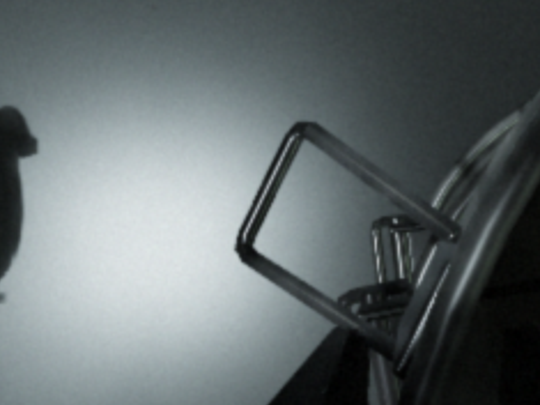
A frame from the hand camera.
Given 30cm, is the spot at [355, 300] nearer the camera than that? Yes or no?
Yes.

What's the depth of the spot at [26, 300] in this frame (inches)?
Approximately 12.2in.

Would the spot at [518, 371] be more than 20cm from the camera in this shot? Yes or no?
No.

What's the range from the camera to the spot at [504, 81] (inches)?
About 9.8in from the camera.

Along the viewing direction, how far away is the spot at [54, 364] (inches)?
12.2in.

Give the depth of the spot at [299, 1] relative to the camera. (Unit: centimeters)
I'd estimate 26.6cm.

